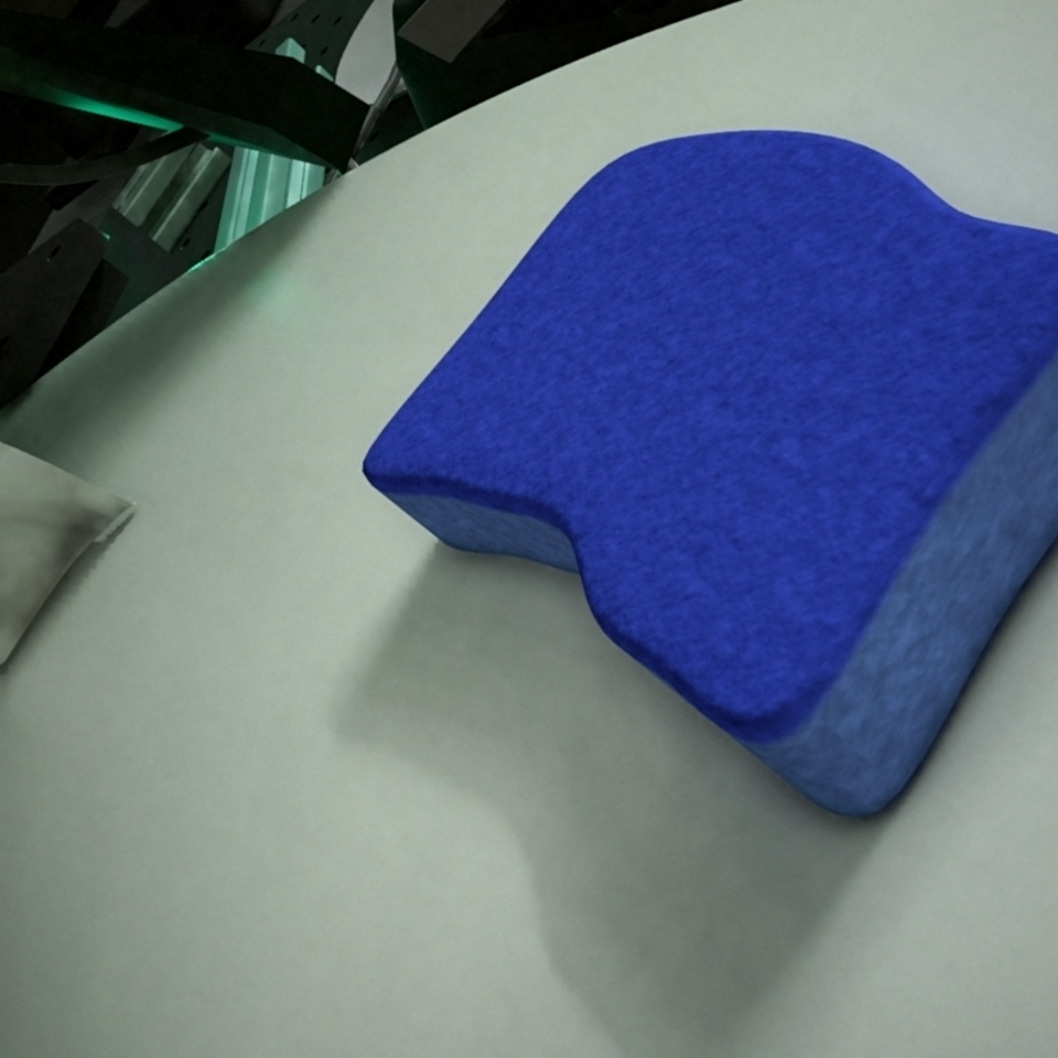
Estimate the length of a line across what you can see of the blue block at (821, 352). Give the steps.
Physical size ≈ 6.2 cm
Endpoints: (617, 644), (934, 193)
Size in pixels = √((934 − 617)² + (644 − 193)²) = 551 px
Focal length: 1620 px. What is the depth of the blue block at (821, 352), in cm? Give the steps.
Distance from the camera = focal length × physical size / size in pixels = 1620 × 6.2 / 551 = 18.2 cm
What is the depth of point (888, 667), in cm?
15.5
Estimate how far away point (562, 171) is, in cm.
30.5
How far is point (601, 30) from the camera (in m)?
0.500
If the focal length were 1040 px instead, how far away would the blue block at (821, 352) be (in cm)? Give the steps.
Distance from the camera = focal length × physical size / size in pixels = 1040 × 6.2 / 551 = 11.7 cm
